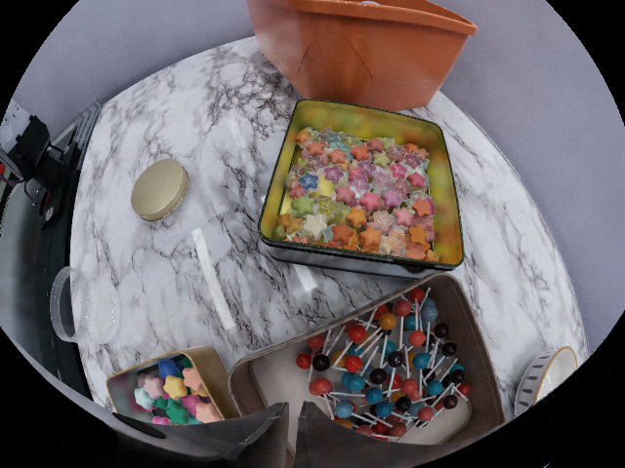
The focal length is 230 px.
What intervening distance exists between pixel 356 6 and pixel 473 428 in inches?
16.21

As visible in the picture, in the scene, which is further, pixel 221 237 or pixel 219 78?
pixel 219 78

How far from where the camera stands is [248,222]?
0.740 ft

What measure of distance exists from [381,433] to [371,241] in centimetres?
17.8

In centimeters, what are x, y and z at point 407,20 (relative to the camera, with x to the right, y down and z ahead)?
(9.1, -20.5, 13.6)

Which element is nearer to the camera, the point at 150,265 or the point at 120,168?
the point at 150,265

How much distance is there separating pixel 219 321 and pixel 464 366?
0.238 meters

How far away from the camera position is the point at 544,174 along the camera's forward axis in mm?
227

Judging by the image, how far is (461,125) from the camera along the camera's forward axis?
0.297m

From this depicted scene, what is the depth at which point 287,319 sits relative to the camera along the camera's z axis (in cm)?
19.2

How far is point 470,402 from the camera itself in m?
0.151

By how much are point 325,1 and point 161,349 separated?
36.1 centimetres

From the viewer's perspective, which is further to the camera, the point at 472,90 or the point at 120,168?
the point at 472,90

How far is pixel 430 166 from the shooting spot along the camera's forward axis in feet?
0.801

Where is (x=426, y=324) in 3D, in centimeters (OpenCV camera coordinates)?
(10.1, 8.1, 17.5)

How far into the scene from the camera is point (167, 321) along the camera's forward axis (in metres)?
0.185

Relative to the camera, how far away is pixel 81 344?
0.161m
